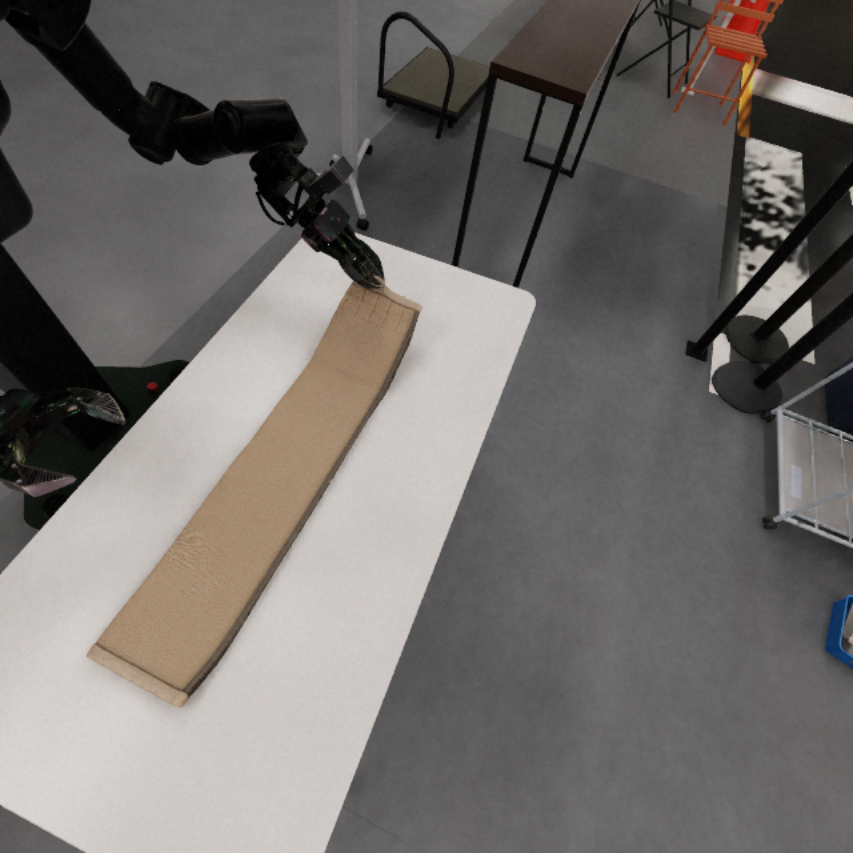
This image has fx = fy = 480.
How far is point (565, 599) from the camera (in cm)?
158.3
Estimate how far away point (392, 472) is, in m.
0.874
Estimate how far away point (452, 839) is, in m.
1.223
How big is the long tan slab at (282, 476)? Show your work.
Real size ≈ 78.7 cm
Endpoints: (134, 683), (409, 299)
Apparent size = √((409 - 134)² + (683 - 299)²) = 472 px
